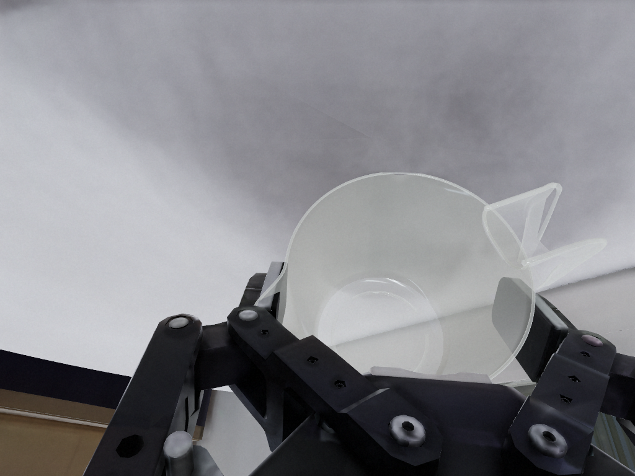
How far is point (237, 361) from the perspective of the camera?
0.110 metres

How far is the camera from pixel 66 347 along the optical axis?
1.227 ft

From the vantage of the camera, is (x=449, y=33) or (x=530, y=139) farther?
(x=530, y=139)

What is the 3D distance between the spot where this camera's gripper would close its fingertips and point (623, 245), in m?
0.113

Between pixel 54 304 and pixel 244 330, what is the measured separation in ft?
0.809

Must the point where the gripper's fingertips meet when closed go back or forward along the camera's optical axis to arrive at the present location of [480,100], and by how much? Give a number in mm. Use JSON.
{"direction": "back", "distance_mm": 51}

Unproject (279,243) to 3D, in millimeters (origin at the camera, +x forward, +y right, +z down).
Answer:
(195, -19, 3)

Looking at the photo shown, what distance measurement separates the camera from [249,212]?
6.89 inches

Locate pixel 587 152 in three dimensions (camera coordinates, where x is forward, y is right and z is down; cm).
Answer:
(13.4, 9.4, -3.0)

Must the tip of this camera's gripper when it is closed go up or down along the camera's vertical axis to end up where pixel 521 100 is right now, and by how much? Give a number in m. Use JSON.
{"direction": "up", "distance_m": 0.060}

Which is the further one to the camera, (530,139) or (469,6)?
(530,139)

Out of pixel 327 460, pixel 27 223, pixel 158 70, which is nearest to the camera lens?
pixel 327 460

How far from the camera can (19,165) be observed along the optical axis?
0.157m

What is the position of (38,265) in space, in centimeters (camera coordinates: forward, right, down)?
(23.1, -16.7, 1.7)

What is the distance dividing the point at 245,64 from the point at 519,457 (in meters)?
0.116

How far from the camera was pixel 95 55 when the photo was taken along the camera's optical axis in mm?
114

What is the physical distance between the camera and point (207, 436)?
0.926 meters

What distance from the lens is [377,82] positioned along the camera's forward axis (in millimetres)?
116

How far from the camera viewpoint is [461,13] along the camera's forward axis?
3.88 inches

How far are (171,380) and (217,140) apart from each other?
0.086 m

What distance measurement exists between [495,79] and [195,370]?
0.393 feet

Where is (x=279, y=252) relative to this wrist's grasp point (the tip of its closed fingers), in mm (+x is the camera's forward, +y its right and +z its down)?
(32, -50, -10)

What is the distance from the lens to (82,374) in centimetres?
77.0

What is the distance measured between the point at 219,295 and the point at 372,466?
0.198 m

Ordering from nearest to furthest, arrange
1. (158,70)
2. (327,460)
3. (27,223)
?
(327,460) < (158,70) < (27,223)

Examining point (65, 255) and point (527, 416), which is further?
point (65, 255)

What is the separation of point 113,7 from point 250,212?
0.091 meters
